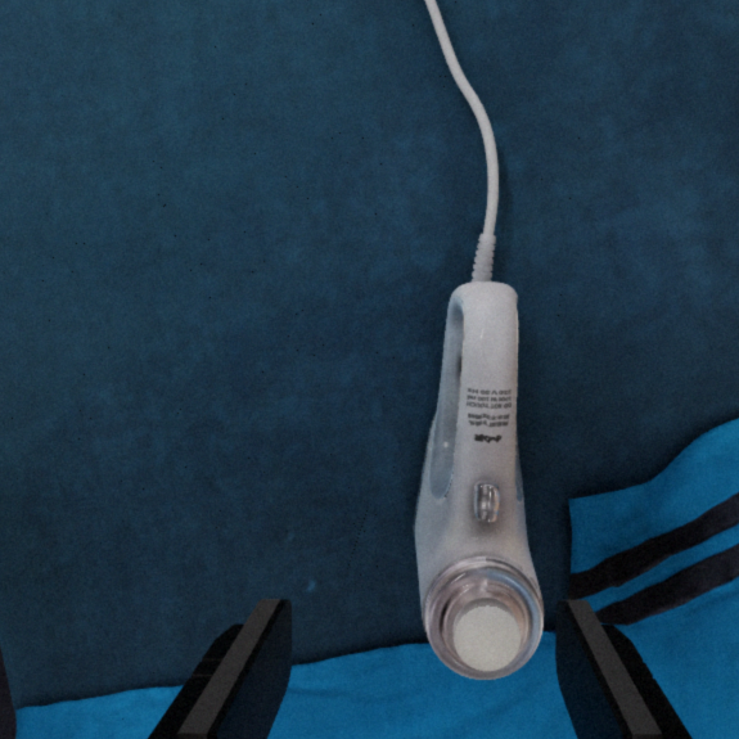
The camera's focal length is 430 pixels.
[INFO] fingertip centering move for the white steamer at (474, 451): right by 2.3cm and up by 1.5cm
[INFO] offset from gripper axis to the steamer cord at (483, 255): right by 3.2cm and up by 11.6cm
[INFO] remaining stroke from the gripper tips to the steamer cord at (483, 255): 14.4cm
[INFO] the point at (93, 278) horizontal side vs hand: left
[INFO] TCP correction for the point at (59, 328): left by 25.5cm and up by 7.2cm
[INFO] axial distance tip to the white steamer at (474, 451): 10.1cm
